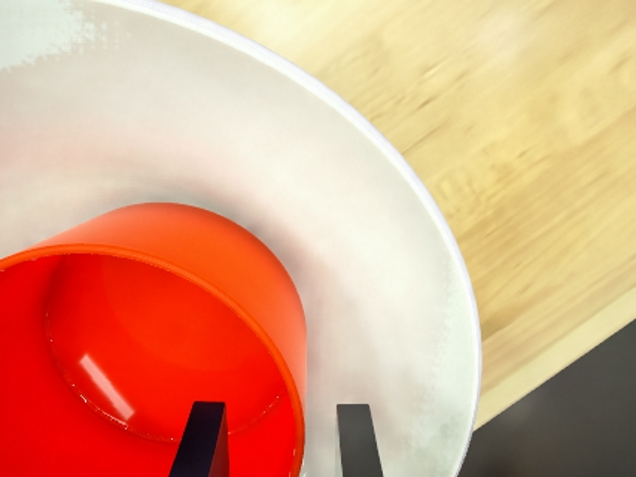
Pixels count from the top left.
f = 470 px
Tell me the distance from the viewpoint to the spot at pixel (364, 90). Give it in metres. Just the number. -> 0.15
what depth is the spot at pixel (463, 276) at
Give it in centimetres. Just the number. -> 9
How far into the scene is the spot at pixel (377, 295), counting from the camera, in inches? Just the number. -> 5
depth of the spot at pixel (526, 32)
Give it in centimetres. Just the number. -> 16
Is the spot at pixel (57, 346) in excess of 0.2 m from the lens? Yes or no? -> no
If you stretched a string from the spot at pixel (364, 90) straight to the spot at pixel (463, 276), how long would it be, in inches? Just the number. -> 3
